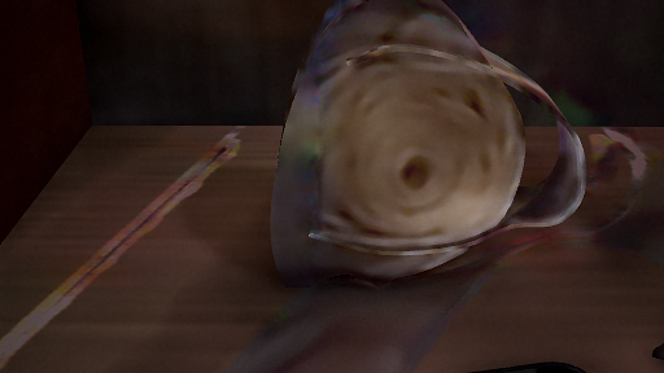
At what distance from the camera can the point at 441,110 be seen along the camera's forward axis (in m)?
0.266

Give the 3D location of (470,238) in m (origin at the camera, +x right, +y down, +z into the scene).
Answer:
(0.052, 0.020, 0.287)

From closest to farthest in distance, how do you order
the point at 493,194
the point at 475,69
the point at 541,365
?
the point at 541,365, the point at 475,69, the point at 493,194

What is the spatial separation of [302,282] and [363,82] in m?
0.084

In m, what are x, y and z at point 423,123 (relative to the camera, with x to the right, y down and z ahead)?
(0.032, -0.022, 0.268)

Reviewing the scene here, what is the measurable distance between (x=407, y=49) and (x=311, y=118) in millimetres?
41

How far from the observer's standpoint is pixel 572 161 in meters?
0.284

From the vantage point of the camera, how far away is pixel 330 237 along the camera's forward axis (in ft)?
0.937

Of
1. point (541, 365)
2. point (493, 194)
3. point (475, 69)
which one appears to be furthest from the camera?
point (493, 194)

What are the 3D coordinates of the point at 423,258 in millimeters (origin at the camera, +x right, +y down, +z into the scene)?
(35, 27, 292)

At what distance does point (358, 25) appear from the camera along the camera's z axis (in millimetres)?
253

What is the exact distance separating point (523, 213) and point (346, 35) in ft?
0.314

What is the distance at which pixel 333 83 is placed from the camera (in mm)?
262

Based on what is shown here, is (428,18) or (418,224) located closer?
(428,18)

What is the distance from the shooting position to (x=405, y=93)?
26.3 centimetres

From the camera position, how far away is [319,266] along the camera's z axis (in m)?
0.294

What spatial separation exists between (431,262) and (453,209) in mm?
24

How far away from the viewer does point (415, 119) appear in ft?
0.878

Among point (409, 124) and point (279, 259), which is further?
point (279, 259)

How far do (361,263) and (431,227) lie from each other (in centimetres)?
3.0

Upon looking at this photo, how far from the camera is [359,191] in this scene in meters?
0.280

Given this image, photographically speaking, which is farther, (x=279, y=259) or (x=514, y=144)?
(x=279, y=259)

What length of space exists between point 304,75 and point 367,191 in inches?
1.93
